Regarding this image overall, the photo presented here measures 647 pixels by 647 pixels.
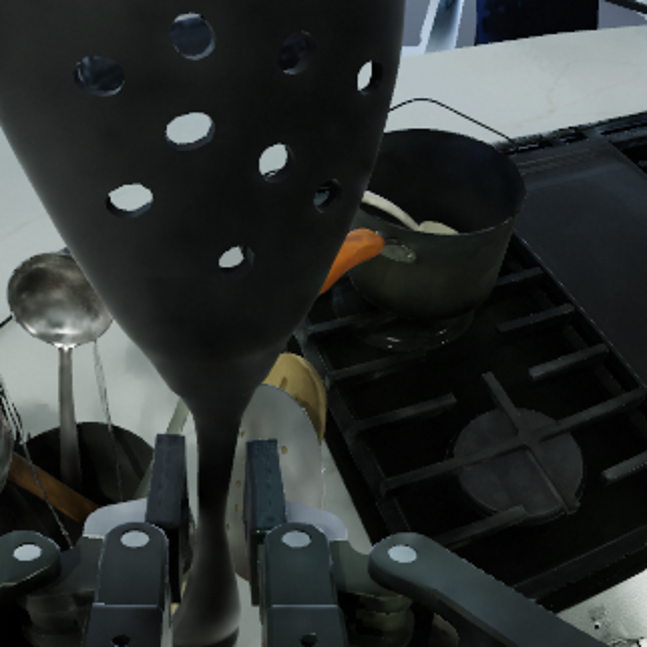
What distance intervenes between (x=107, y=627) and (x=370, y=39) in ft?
0.306

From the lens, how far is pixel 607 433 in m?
0.665

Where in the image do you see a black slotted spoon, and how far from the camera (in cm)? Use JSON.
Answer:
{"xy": [201, 209], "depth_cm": 9.7}

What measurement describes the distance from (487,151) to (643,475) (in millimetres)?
339

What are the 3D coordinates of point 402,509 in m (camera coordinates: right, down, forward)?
(0.067, 0.155, 0.611)

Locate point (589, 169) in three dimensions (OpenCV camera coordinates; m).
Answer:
(0.337, -0.179, 0.890)

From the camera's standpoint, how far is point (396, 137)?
28.39 inches

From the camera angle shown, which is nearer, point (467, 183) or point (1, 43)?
point (1, 43)

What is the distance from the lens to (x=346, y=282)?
2.434 feet

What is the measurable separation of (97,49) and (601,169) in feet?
2.967

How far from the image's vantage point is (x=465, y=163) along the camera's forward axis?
0.730 meters

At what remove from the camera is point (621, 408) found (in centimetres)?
62.5

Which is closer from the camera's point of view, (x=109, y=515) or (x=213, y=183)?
(x=213, y=183)

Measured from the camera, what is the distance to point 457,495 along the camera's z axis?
1.988ft

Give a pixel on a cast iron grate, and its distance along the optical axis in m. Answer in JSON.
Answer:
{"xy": [561, 575], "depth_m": 0.507}

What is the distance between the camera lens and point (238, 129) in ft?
0.299

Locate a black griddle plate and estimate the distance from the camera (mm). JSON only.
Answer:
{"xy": [635, 256], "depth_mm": 770}

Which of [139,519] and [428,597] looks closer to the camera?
[428,597]

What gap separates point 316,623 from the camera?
11.0 centimetres

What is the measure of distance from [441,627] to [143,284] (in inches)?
3.25
